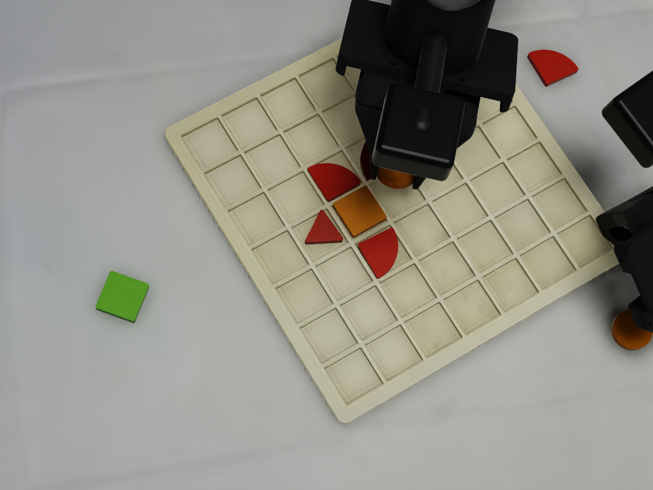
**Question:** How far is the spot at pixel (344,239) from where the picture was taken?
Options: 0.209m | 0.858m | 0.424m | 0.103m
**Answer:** 0.858m

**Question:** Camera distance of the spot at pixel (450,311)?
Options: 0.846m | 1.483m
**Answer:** 0.846m

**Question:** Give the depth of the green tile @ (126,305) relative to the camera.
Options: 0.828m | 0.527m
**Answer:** 0.828m

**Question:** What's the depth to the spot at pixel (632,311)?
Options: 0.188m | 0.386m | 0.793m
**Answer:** 0.793m

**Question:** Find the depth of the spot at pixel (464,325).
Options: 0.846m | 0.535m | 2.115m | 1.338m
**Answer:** 0.846m

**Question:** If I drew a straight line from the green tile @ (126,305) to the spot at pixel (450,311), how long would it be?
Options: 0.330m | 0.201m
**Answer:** 0.201m

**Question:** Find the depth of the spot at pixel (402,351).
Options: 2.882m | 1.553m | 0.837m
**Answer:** 0.837m

